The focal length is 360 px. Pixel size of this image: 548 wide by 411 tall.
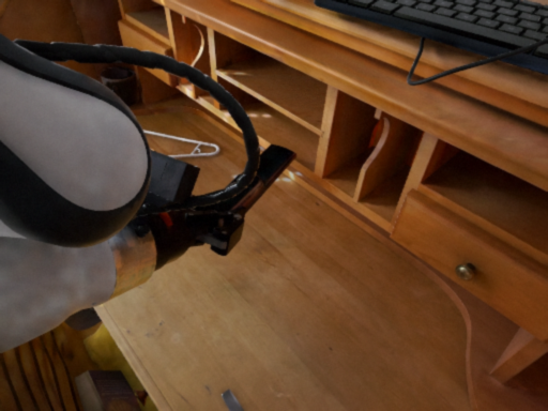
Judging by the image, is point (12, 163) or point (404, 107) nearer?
point (12, 163)

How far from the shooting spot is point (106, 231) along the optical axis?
0.215 meters

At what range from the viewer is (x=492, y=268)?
0.402 metres

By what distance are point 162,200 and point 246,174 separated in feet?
0.276

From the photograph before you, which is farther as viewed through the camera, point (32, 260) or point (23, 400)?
point (23, 400)

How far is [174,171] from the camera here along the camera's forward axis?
0.314 metres

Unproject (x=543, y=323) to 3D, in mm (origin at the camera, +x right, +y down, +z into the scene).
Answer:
(288, 127, 388)

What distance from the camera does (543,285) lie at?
0.367m

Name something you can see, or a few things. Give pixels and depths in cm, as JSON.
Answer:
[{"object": "silver utensil", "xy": [232, 404], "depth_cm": 48.7}, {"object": "black cable", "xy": [420, 82], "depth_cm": 27.2}, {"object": "small drawer", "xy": [476, 261], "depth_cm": 41.3}]

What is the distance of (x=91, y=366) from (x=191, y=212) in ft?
1.937

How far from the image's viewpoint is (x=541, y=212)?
0.413m

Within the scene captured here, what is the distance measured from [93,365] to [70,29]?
0.787 meters

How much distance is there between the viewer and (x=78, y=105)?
0.622ft

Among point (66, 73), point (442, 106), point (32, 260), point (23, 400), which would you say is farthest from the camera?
point (23, 400)

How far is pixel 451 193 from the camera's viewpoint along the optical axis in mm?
432

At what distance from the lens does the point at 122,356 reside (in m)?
0.799

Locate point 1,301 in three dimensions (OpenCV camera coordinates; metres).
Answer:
(-0.172, 0.061, 0.229)

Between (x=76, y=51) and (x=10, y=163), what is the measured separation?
3.17 inches
